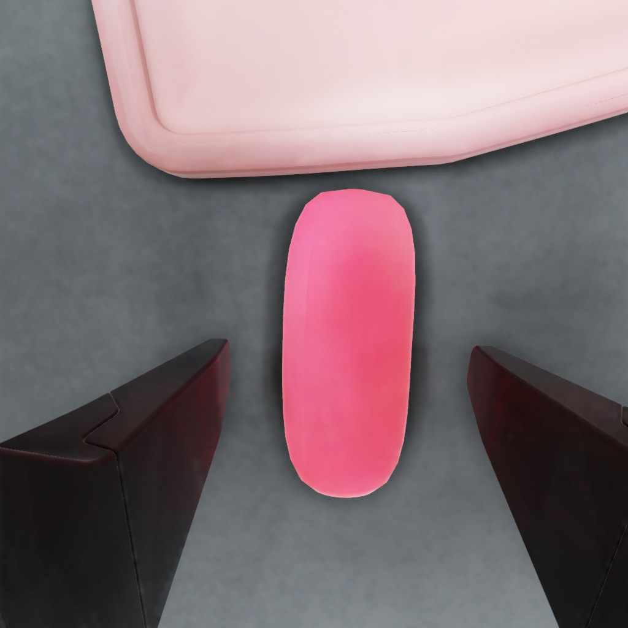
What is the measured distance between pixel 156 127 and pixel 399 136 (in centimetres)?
5.5

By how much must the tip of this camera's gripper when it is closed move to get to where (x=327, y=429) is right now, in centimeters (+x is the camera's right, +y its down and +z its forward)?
(-0.5, 1.5, 0.1)

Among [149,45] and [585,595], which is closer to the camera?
[585,595]

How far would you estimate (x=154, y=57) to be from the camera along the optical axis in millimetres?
110

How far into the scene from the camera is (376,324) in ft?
0.353

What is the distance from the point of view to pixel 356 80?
0.111 meters

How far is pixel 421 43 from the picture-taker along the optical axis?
110mm

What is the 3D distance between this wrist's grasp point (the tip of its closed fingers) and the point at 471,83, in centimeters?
7.0

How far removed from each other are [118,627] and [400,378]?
7.3cm

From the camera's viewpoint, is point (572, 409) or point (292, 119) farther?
point (292, 119)

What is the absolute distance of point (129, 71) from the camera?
10.7cm

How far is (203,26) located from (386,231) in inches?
2.45

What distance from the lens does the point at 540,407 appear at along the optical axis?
7.9 cm

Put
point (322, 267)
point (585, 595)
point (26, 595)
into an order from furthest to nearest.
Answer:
point (322, 267) → point (585, 595) → point (26, 595)

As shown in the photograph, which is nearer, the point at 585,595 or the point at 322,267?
the point at 585,595

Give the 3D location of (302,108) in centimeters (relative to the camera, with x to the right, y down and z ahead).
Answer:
(-0.3, -4.7, 11.2)

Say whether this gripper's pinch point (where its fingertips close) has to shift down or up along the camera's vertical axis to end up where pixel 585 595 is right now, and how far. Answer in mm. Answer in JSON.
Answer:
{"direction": "down", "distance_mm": 29}

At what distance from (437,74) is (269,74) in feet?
0.126

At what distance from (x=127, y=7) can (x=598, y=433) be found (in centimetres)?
12.2

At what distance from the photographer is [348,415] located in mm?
110

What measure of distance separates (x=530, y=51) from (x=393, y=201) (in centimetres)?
4.6

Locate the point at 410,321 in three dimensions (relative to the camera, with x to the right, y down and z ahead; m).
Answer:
(0.023, 0.002, 0.114)

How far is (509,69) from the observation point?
110mm

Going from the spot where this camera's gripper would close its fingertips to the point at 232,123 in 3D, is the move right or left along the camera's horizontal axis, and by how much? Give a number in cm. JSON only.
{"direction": "left", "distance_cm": 2.7}

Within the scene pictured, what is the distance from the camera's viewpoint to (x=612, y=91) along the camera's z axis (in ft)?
0.352

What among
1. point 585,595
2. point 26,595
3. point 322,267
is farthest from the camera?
point 322,267

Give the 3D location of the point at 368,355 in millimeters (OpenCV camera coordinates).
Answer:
(12, 9, 108)
